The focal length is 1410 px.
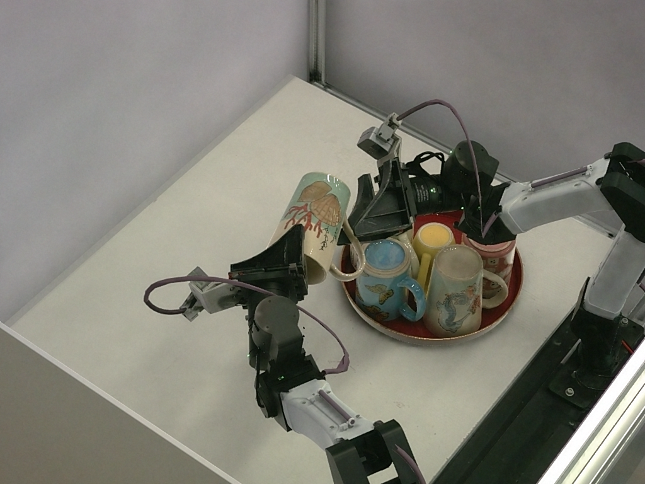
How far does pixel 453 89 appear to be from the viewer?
2539mm

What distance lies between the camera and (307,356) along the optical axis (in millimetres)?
1839

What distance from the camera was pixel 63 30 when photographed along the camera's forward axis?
2.066 metres

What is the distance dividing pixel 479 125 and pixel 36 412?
1518mm

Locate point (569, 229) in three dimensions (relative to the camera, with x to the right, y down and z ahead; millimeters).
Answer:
(423, -22, 2427)

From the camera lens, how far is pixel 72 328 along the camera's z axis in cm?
228.1

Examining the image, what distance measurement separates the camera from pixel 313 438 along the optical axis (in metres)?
1.738

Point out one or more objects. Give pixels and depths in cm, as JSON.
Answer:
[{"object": "cream patterned mug", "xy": [450, 296], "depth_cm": 219.2}]

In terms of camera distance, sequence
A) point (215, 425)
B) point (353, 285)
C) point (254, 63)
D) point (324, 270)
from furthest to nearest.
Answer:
point (254, 63) > point (353, 285) > point (215, 425) > point (324, 270)

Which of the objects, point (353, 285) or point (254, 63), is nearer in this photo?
point (353, 285)

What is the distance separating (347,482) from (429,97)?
114.3 centimetres

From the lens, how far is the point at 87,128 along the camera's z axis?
222.9cm

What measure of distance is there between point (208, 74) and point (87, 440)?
1.390 meters

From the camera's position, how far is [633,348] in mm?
2255

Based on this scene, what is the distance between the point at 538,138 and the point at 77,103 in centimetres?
81.4

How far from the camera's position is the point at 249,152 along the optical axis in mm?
2549

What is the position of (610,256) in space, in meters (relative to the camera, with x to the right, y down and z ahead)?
(0.415, 0.020, 2.037)

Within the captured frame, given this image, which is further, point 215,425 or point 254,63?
point 254,63
